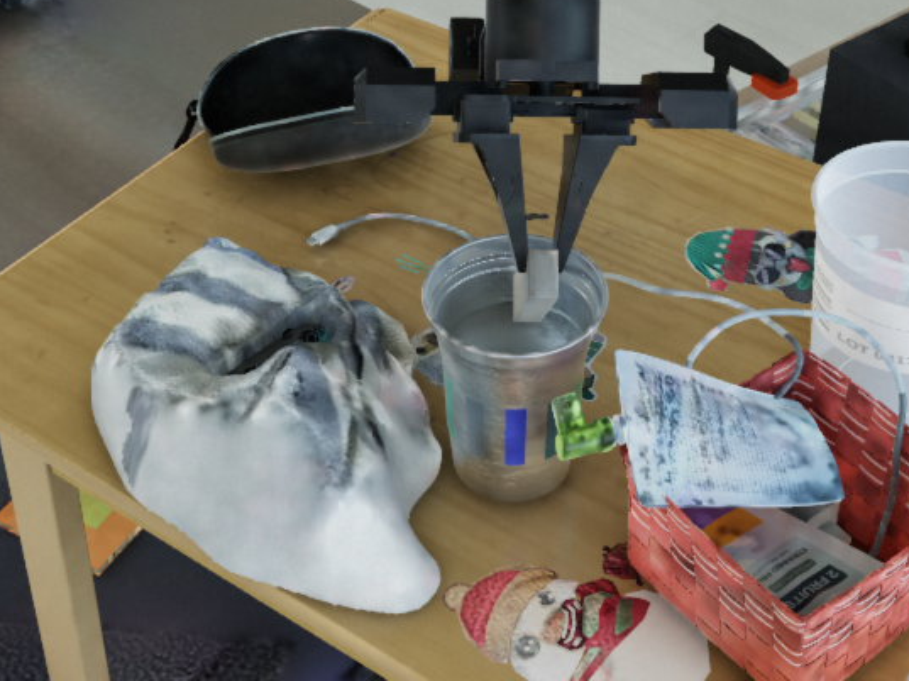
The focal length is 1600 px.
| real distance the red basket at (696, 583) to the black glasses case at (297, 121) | 0.43 m. |
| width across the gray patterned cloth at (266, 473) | 0.20 m. |
